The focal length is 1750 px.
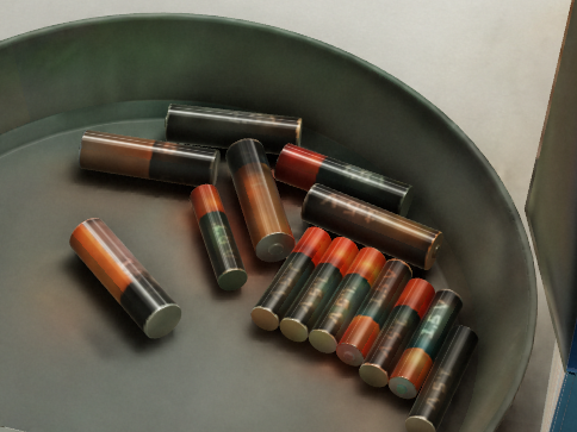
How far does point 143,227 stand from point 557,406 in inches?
10.27

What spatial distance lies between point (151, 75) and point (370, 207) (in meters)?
0.104

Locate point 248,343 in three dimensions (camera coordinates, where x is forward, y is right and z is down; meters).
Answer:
(0.588, -0.013, 0.043)

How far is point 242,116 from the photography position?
2.120 ft

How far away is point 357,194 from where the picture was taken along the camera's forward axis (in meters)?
0.625

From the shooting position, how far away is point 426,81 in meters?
0.691

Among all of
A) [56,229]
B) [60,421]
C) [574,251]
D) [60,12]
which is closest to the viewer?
[574,251]

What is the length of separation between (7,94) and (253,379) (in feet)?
0.492

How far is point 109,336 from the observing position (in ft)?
1.929

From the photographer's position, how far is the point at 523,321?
1.830ft

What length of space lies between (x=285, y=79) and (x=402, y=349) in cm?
12.7

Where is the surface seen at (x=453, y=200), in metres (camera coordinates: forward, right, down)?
(0.616, 0.058, -0.005)

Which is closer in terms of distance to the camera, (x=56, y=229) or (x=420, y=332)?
(x=420, y=332)

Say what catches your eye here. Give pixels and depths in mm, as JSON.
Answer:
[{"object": "battery", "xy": [397, 323], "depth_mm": 583}]

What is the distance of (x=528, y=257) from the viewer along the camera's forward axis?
1.884ft

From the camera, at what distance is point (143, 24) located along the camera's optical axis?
652mm

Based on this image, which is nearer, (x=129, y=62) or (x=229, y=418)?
(x=229, y=418)

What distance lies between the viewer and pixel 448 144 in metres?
0.618
